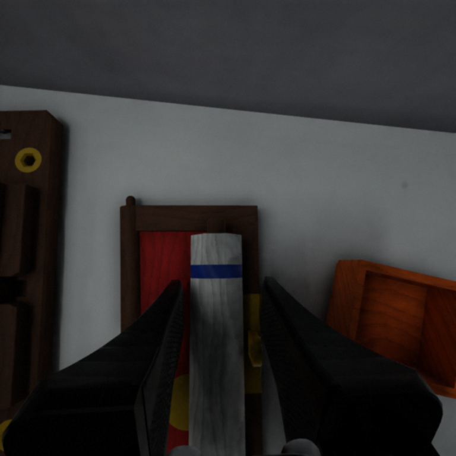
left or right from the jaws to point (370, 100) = right
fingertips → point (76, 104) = 14.2 centimeters
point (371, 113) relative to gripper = right by 9.5 centimeters; up by 8.1 centimeters; forward by 6.9 centimeters
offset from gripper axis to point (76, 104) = left by 8.4 centimeters; up by 8.6 centimeters
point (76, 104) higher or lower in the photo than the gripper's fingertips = higher
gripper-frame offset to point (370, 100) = right by 8.7 centimeters; up by 8.8 centimeters; forward by 5.8 centimeters
